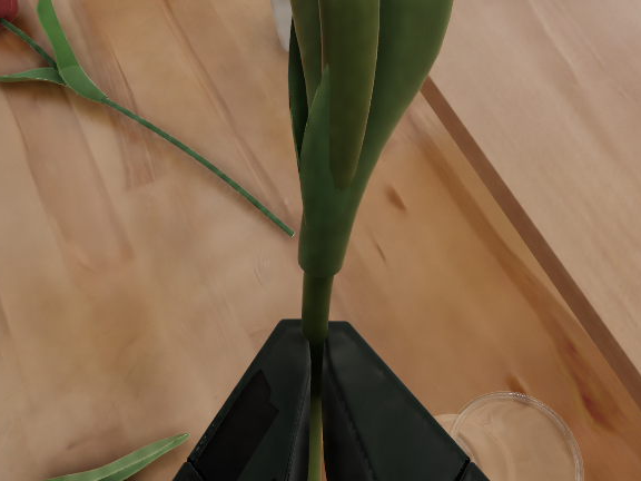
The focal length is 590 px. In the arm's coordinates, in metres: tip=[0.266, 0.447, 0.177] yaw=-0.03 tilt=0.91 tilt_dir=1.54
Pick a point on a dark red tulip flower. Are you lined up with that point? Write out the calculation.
Dark red tulip flower: pixel (66, 76)
Spot straight below the gripper: (297, 456)
Gap right in the image ~ -0.161 m
Gap up in the image ~ 0.250 m
Image right, in the arm's axes = (cos(yaw), sin(yaw)) = (cos(-0.03), sin(-0.03)) = (1.000, -0.030)
Image up, in the arm's axes = (-sin(yaw), cos(yaw)) = (0.030, 1.000)
Move = gap right * image right + gap up * image up = -0.161 * (1.000, -0.030) + 0.250 * (0.030, 1.000) = (-0.153, 0.255) m
New position = tip + move = (0.266, 0.447) + (-0.153, 0.255) = (0.113, 0.702) m
Distance to move = sqrt((-0.153)**2 + 0.255**2) = 0.297 m
Lined up (within 0.02 m)? 0.297 >= 0.02, so no
